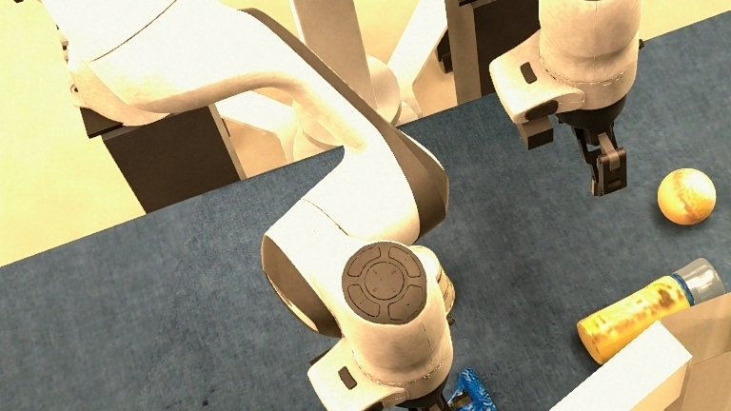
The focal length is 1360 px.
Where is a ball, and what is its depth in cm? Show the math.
Position in the image: (696, 204)
Edge pixels: (657, 196), (715, 196)
Apparent size = 715 − 657 = 58 px
Real size ≈ 6.3 cm
Distance = focal length × real size ÷ apparent size = 1360 × 6.3 ÷ 58 = 147.7 cm
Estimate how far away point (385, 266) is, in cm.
109.8
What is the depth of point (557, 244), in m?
1.577
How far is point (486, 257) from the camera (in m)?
1.580
